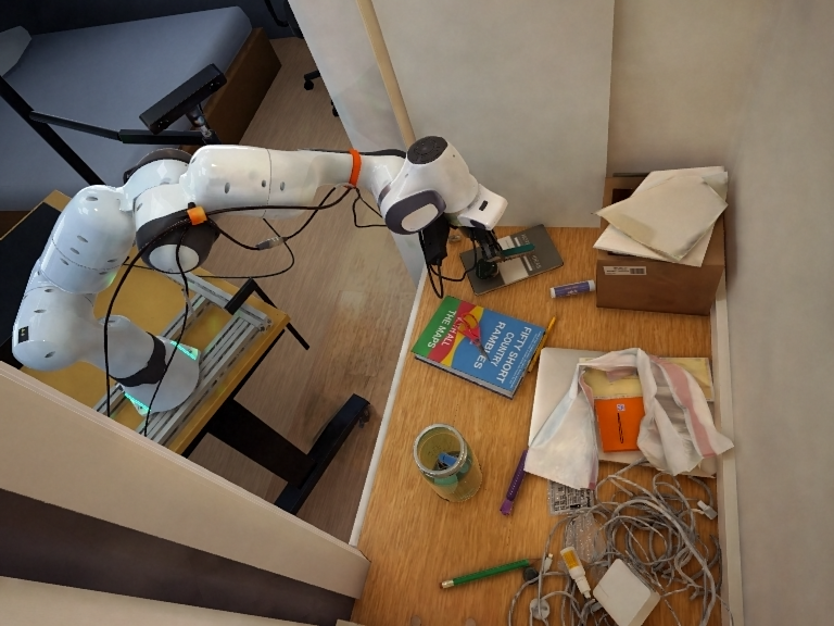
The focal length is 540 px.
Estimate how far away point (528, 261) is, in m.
1.231
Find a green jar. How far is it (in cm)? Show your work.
Pixel: (472, 475)
Opposite edges: (433, 489), (478, 460)
Apparent size = sqrt((478 - 433)^2 + (489 - 460)^2) = 54 px
Actual size: about 9.2 cm
Depth = focal length * actual size / apparent size = 540 * 9.2 / 54 = 92.0 cm
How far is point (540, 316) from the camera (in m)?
1.158
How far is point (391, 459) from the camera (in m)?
1.072
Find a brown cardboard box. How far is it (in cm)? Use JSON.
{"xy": [692, 284], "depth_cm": 99.1}
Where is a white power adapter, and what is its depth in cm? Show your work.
Pixel: (611, 595)
Opposite edges: (608, 613), (639, 580)
Apparent size = sqrt((639 - 608)^2 + (613 - 580)^2) = 45 px
Actual size: about 7.0 cm
Depth = focal length * actual size / apparent size = 540 * 7.0 / 45 = 84.0 cm
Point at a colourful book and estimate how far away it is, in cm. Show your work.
Pixel: (500, 335)
Opposite edges: (429, 321), (529, 365)
Apparent size = sqrt((529 - 429)^2 + (365 - 321)^2) = 109 px
Actual size: about 23.8 cm
Depth = focal length * actual size / apparent size = 540 * 23.8 / 109 = 117.9 cm
